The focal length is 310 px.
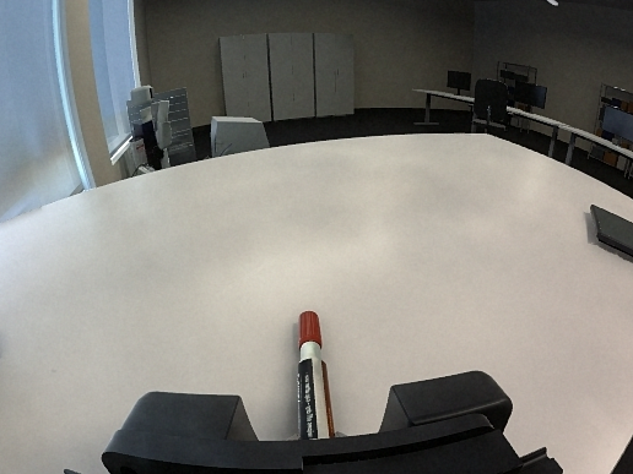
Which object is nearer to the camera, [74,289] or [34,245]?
[74,289]

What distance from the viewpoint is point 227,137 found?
5.764 feet

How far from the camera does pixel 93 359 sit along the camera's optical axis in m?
0.18

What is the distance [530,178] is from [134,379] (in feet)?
2.35

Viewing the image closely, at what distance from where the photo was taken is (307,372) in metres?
0.16

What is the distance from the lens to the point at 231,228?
1.165ft

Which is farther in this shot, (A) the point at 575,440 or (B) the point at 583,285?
(B) the point at 583,285

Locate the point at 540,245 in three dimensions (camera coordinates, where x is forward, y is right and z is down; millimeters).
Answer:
(307, 275, 6)

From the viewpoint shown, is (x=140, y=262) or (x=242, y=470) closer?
(x=242, y=470)

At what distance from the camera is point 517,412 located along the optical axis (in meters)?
0.14

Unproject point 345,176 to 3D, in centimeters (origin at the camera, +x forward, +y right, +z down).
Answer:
(49.5, 4.7, -9.9)

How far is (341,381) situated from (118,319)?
0.20m

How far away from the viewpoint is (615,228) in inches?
12.21

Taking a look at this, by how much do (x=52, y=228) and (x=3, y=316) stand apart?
9.28 inches

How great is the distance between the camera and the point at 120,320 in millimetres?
223

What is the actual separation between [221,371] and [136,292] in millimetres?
135

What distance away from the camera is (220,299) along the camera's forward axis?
24.8 centimetres

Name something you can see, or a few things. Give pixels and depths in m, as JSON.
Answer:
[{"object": "tablet", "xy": [625, 239], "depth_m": 0.283}, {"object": "marker", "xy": [308, 387], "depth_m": 0.150}]
